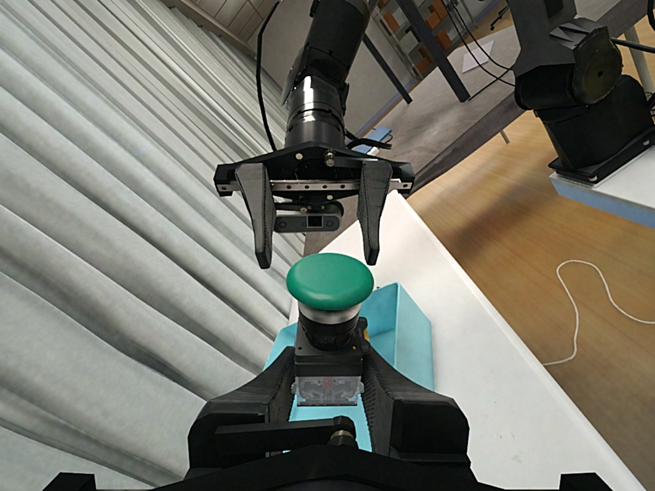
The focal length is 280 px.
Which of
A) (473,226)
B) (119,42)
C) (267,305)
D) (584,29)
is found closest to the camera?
(584,29)

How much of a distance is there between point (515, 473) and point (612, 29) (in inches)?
44.16

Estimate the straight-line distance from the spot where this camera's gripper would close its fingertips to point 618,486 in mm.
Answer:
271

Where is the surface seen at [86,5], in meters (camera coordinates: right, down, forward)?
(-1.009, -1.007, 1.164)

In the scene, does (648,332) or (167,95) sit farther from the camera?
(167,95)

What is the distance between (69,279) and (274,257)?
2.054 feet

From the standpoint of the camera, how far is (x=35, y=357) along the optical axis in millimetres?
327

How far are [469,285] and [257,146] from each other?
1558mm

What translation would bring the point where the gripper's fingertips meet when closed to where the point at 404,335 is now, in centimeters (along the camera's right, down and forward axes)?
(10.3, 5.5, 21.6)

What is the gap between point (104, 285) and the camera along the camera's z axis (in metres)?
0.433

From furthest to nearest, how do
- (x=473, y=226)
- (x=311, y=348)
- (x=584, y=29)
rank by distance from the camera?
(x=473, y=226), (x=584, y=29), (x=311, y=348)

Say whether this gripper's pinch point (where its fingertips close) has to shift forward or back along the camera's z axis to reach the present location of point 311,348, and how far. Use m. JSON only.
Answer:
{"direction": "back", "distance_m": 0.028}

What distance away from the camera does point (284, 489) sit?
6.2cm

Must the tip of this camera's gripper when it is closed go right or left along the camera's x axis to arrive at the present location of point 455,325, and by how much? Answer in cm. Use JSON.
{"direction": "right", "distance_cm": 19.5}

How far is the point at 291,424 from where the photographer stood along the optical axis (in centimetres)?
8.0

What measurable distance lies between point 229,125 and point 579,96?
5.385 ft

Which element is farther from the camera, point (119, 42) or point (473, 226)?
point (473, 226)

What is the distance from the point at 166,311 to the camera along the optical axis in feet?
1.860

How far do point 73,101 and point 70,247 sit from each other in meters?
0.503

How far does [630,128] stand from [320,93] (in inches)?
16.19

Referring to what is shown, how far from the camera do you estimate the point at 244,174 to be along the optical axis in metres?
0.199

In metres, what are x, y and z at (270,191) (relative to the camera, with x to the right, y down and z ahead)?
(-0.045, -0.043, 0.219)

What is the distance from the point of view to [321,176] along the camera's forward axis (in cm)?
23.6

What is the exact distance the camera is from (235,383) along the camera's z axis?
1.723ft

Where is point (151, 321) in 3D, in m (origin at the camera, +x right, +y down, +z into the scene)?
(-0.292, 0.126, 0.462)

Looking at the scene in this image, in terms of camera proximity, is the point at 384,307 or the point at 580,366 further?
the point at 580,366

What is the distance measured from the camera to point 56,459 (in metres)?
0.292
